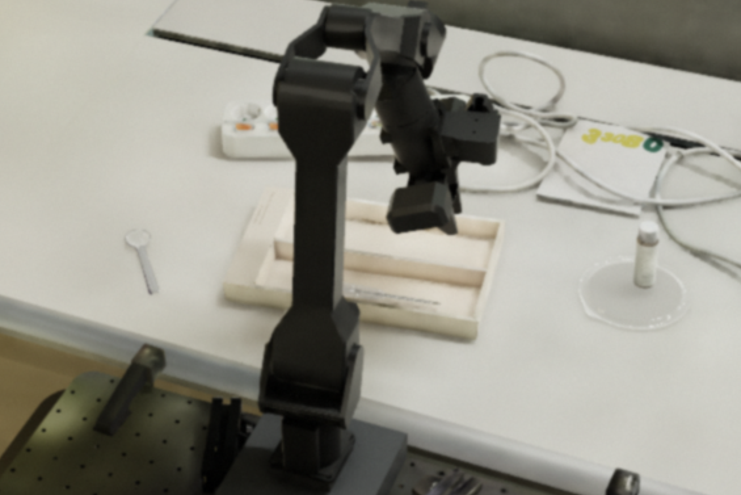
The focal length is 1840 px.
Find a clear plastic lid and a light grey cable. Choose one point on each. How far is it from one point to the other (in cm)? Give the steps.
Clear plastic lid: pixel (609, 300), depth ≈ 200.8 cm
Light grey cable: pixel (558, 118), depth ≈ 229.1 cm
Difference across the image ≈ 19.0 cm
Depth difference = 229.1 − 200.8 = 28.3 cm
Distance = √(difference across the image² + depth difference²) = √(19.0² + 28.3²) = 34.1 cm
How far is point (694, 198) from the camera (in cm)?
214.3
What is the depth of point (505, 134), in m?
2.268
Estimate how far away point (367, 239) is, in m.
2.125
